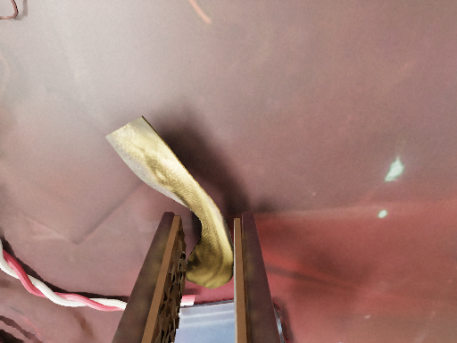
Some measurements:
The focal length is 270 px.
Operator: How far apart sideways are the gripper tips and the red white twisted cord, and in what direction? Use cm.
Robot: Left: 4.9 cm
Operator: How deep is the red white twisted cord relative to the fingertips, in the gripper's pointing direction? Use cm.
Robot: 0.9 cm
